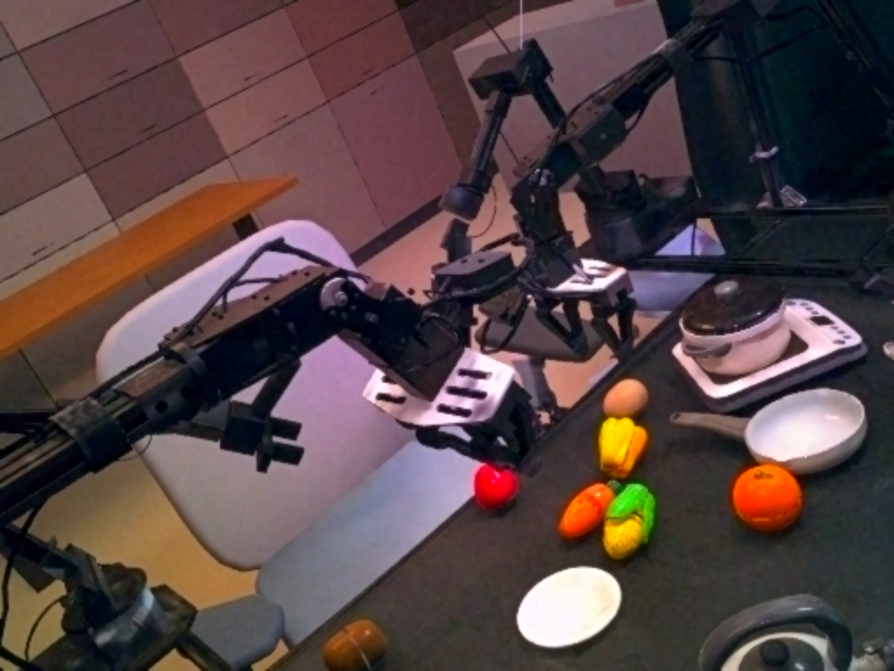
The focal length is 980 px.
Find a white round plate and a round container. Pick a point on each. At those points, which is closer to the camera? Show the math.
White round plate: at (566, 612), depth ~ 90.0 cm
Round container: at (763, 348), depth ~ 105.5 cm
Depths: 90.0 < 105.5
Answer: white round plate
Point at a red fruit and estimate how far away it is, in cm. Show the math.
Pixel: (498, 490)
Edges: (483, 488), (516, 477)
Apparent size = sqrt((516 - 483)**2 + (488 - 477)**2) = 35 px
Actual size ~ 4.0 cm
Distance from the camera = focal length * actual size / apparent size = 980 * 4.0 / 35 = 112.0 cm
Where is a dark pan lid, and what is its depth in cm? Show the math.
Pixel: (727, 310)
Edges: (682, 322), (783, 288)
Apparent size = sqrt((783 - 682)**2 + (322 - 288)**2) = 107 px
Actual size ~ 11.4 cm
Distance from the camera = focal length * actual size / apparent size = 980 * 11.4 / 107 = 104.4 cm
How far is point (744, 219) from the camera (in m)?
1.589
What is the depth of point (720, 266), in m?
1.384
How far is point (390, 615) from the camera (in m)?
1.004
